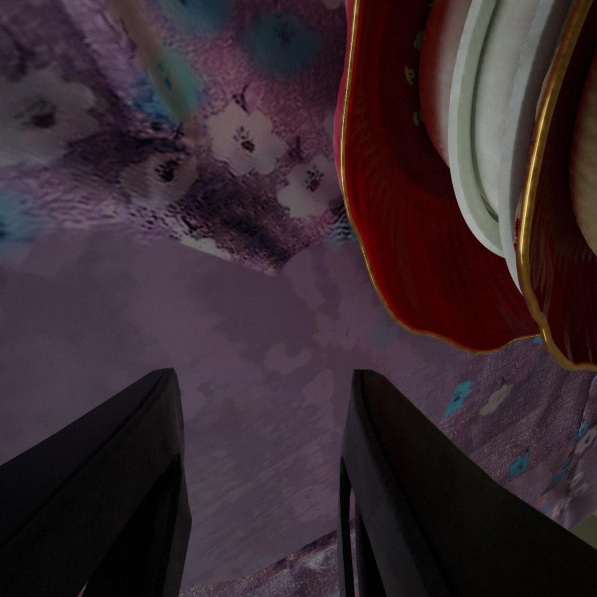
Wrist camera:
I want to know how far the spot at pixel (503,491) is from the camera. [centimetres] Leave out the unit. 4.5
What's the distance from my viewpoint to the white bowl at (450,99)? [centimetres] Leave out the unit. 15.4
Depth estimate for the spot at pixel (400,209), please. [centimetres] Leave out the unit. 21.8
Is the spot at pixel (455,163) less than 30 cm out from the lens? Write 1 for yes and 0 for no. 1
between the spot at pixel (346,90) and the spot at pixel (589,328) which is further from camera spot at pixel (589,328)
Find the depth of the spot at pixel (340,118). [centimetres] Leave out the unit. 14.3
